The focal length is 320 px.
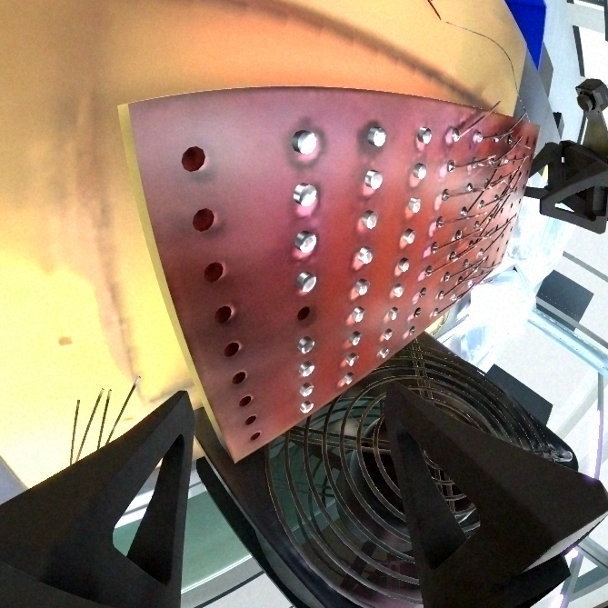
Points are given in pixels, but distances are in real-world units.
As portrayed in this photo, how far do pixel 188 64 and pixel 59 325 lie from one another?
0.324 ft

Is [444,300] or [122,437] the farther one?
[444,300]

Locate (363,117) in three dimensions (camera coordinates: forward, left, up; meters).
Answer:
(0.087, -0.018, 0.057)

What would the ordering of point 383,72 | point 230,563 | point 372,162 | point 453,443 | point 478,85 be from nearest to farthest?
1. point 453,443
2. point 372,162
3. point 383,72
4. point 478,85
5. point 230,563

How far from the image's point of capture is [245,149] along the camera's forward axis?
0.07m

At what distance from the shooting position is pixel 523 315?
470mm

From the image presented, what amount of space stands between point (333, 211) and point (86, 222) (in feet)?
0.26

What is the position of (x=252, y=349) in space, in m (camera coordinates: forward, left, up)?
(0.107, 0.017, -0.015)

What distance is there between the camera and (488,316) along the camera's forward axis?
17.98 inches

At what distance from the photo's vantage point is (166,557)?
6.6 cm

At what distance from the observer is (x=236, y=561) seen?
0.48m

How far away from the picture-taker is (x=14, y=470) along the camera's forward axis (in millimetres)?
97

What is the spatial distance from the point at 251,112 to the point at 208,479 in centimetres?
20.2

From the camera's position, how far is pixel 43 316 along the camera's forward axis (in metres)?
0.09

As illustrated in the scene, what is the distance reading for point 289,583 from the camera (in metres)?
0.13

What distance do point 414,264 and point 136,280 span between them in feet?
0.42

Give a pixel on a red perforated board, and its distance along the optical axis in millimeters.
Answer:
[271,218], 85 millimeters

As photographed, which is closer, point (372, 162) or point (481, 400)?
point (372, 162)
